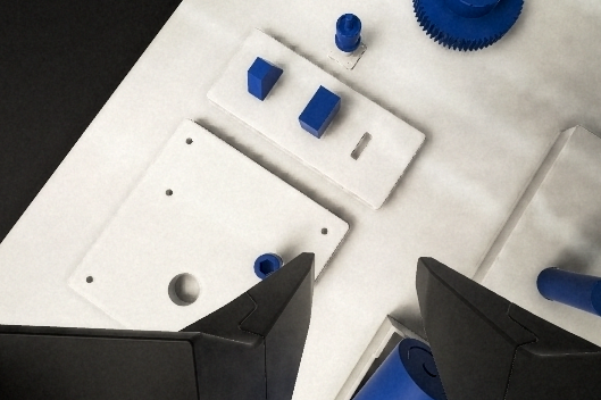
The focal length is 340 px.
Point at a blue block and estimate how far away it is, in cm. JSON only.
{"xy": [264, 83], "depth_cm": 17.7}
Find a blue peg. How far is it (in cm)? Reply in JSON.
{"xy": [574, 288], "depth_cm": 14.8}
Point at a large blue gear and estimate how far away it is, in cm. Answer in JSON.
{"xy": [459, 26], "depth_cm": 19.1}
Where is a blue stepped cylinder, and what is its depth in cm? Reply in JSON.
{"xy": [348, 41], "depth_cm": 17.7}
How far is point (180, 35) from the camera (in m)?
0.201
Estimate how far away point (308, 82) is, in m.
0.190
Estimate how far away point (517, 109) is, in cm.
19.7
